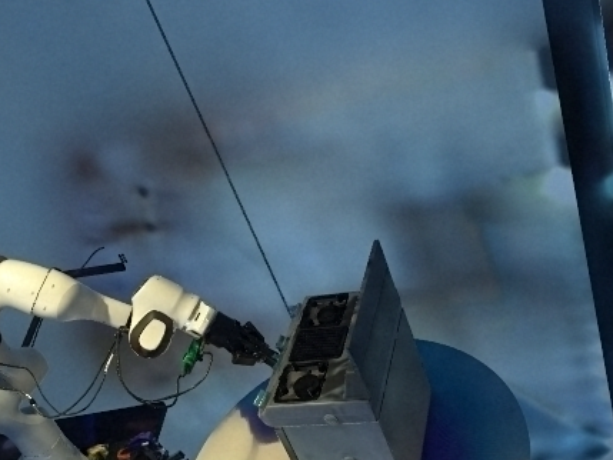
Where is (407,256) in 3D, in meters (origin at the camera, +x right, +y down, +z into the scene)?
(0.320, 0.083, 2.647)

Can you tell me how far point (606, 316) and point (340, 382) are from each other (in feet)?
4.074

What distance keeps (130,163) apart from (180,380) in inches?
38.31

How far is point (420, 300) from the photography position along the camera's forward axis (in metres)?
2.749

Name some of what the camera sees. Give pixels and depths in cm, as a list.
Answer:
- grey toy oven [342,409]: 178.1 cm

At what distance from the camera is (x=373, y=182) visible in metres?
2.501

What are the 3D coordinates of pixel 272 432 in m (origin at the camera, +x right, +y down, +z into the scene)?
(-0.094, 0.552, 2.292)

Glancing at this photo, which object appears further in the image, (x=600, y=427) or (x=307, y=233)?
(x=600, y=427)

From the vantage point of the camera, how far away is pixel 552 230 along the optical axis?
2.493m

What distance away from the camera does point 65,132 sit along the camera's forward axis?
2.589 metres

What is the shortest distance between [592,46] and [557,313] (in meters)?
0.913

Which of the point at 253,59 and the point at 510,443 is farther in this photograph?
the point at 253,59

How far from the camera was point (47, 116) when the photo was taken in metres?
2.565

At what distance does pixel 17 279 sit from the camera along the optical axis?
1.833m

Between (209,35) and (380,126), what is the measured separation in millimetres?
537

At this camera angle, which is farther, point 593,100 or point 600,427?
point 600,427

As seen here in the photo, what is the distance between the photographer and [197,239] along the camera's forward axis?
275.6cm

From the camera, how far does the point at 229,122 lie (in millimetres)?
2463
